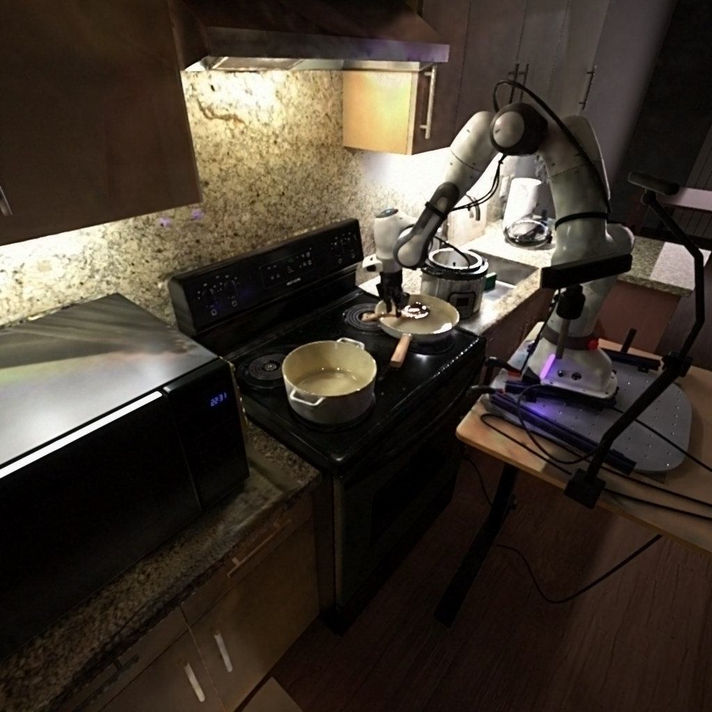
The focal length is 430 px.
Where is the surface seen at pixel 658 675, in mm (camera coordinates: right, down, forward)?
(1016, 1074, 1444)

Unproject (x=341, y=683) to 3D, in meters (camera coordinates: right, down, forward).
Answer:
(-0.049, 1.077, 1.411)

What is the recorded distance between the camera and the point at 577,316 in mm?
678

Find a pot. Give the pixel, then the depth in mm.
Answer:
(313,374), 1230 mm

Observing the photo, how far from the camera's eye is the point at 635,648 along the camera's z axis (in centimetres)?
151.1

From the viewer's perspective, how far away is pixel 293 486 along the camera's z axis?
1.013 m

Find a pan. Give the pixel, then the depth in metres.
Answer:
(434,322), 1.505 metres

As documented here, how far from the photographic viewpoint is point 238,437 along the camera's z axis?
3.051 feet

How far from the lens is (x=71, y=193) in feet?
2.343

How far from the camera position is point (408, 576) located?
1.709 metres

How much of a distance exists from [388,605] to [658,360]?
1251 mm

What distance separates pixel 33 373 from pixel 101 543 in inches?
13.13

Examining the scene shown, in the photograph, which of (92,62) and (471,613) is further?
(471,613)

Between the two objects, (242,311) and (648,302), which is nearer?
(242,311)

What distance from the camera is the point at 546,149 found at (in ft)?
3.101

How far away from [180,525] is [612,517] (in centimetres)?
189.7

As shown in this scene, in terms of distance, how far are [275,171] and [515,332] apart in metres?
1.326

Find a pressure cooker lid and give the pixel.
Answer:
(530, 229)

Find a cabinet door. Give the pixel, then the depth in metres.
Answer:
(274, 622), 1.248 metres

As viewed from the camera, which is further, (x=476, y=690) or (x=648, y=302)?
(x=648, y=302)

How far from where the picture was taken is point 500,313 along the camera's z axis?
5.703ft
